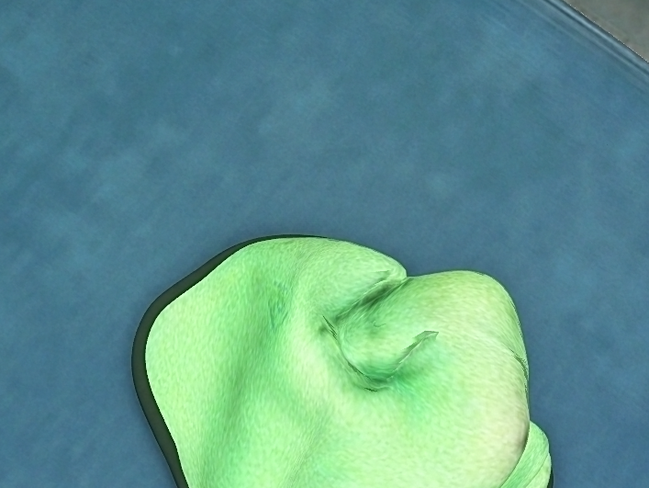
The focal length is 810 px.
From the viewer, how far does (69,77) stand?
1.360 feet

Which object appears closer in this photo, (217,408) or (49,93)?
(217,408)

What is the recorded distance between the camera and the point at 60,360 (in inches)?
15.17

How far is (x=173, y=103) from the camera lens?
417mm

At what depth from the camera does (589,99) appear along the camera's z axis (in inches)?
17.32

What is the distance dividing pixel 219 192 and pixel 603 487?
239mm

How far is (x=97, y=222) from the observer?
1.314 feet

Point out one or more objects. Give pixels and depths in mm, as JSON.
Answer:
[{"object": "green cloth", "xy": [301, 425], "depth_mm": 333}]

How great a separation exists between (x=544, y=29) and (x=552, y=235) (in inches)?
4.69

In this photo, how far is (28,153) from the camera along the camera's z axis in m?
0.41

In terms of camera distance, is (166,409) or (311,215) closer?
(166,409)

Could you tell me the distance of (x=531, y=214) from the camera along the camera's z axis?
42.2 centimetres

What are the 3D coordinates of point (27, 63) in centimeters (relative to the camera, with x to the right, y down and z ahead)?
(-14.9, -9.0, 41.4)

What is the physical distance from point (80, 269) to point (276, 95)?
0.13m

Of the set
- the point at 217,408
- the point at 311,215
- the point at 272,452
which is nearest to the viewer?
the point at 272,452

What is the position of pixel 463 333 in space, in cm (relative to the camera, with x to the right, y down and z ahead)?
(5.6, 3.6, 32.5)

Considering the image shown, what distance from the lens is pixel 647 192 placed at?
1.416 ft

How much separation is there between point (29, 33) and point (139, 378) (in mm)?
184
